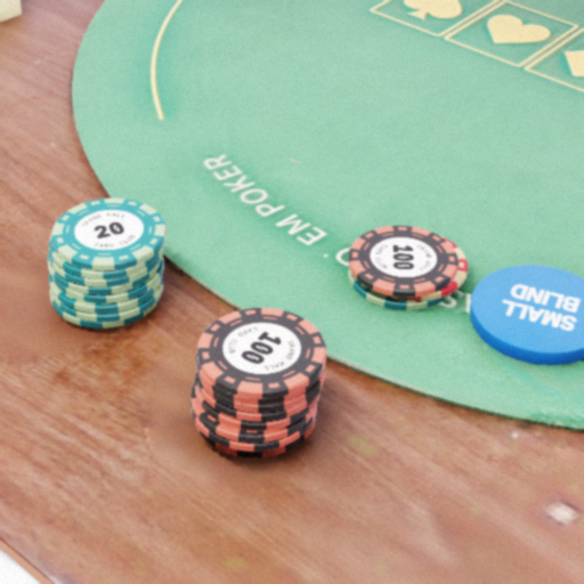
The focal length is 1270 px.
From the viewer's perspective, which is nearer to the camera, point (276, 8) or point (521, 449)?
point (521, 449)

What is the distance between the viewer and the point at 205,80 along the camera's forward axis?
0.577m

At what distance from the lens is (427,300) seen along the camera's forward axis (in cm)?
45.0

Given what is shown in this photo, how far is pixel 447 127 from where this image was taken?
54.8cm

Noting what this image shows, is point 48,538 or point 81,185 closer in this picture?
point 48,538

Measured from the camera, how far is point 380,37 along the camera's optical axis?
611 mm

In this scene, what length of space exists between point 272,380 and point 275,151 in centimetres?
17.5

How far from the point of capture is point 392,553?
0.370 m

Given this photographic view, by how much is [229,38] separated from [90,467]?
0.912ft

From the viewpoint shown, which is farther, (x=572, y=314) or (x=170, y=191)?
(x=170, y=191)

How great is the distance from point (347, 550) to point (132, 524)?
64 mm

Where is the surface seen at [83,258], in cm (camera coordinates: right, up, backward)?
(-7.0, 1.1, -43.0)

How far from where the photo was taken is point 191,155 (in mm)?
528

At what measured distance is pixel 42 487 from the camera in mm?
389

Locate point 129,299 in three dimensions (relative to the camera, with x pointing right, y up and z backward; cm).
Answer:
(-5.6, -0.3, -44.0)

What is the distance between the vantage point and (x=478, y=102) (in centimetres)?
56.5

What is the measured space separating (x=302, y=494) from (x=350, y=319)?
8.1 centimetres
